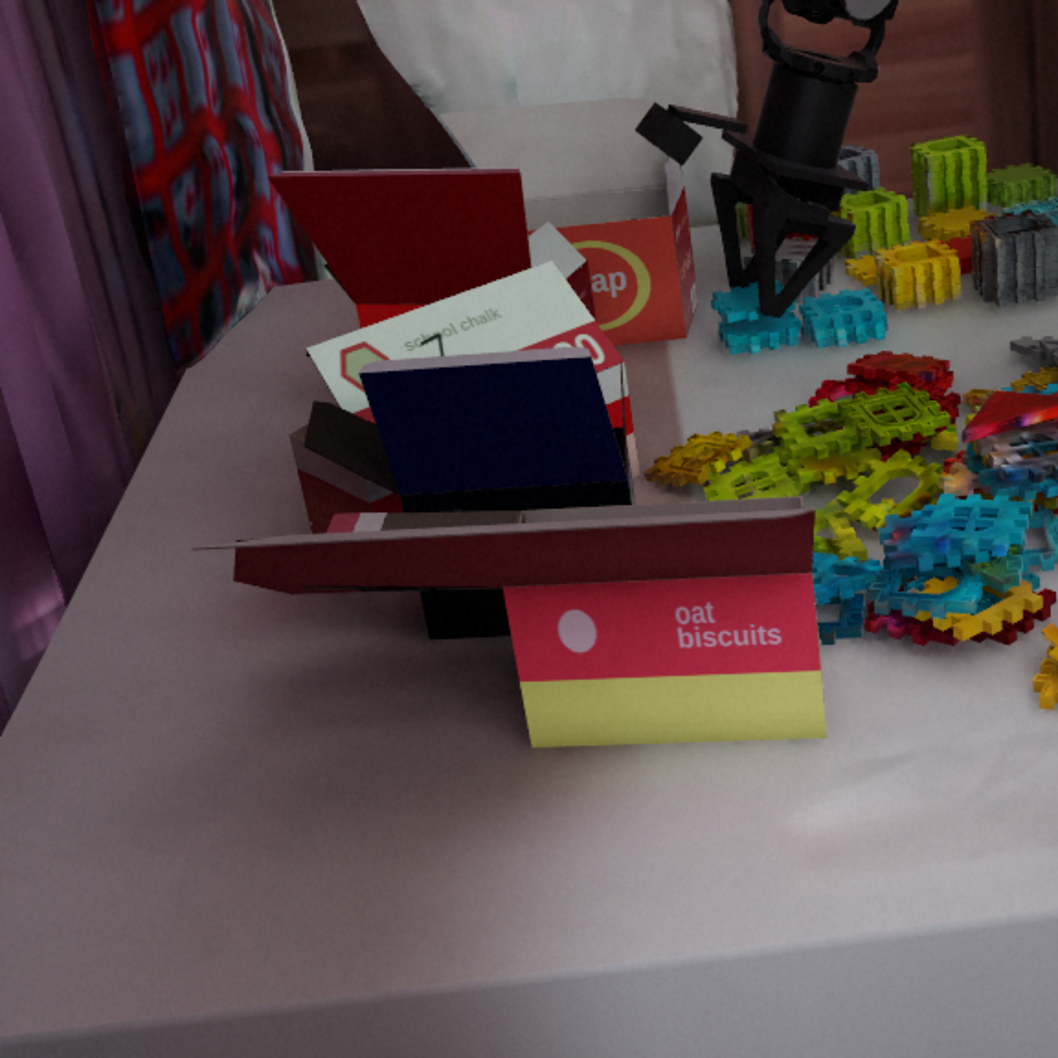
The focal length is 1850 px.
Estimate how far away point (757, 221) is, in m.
1.18
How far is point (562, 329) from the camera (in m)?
1.04
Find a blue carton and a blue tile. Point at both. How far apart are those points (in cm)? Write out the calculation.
Blue carton: at (561, 438), depth ≈ 87.8 cm
Blue tile: at (994, 539), depth ≈ 85.7 cm
Gap across the image ≈ 20.8 cm
Depth gap = 87.8 − 85.7 = 2.1 cm
Total distance = √(gap across the image² + depth gap²) = √(20.8² + 2.1²) = 20.9 cm
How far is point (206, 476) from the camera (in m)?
1.15
